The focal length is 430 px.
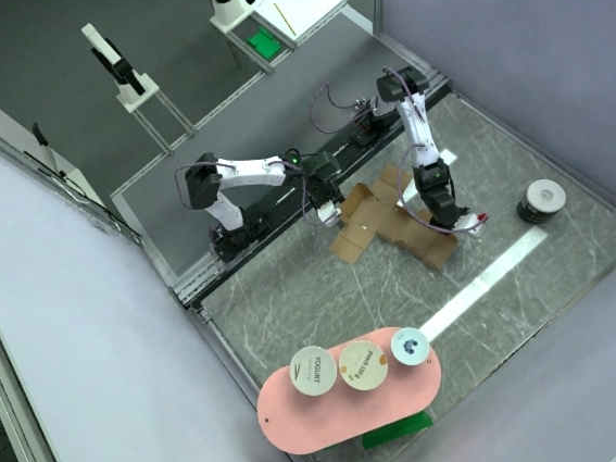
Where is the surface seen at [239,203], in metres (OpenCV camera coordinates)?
(-0.246, -0.096, 1.514)

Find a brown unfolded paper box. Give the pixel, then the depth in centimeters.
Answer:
[422,238], 137.4 centimeters

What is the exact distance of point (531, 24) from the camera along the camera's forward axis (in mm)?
1146

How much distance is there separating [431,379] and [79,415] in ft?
2.15

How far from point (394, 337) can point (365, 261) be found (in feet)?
1.69

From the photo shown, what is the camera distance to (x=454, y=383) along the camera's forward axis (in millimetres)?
1219

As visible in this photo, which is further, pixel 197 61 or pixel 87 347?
pixel 197 61

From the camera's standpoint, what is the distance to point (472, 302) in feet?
4.23

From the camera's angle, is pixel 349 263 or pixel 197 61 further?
pixel 197 61

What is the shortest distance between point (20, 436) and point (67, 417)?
5.3 centimetres

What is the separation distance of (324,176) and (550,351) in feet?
2.15

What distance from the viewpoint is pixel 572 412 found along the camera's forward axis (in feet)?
1.82

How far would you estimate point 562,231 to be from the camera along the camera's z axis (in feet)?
4.35

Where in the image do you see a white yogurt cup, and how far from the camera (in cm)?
(311, 378), 86.5 cm

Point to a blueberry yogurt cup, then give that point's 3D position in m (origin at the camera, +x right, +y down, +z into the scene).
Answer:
(406, 349), at (0.191, 0.233, 0.866)

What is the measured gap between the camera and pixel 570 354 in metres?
0.80

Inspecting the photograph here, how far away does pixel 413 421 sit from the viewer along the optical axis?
111.7 centimetres

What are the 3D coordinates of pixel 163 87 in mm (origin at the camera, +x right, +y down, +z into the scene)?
(-955, -943, 2778)

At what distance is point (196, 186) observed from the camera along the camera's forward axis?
3.526 feet
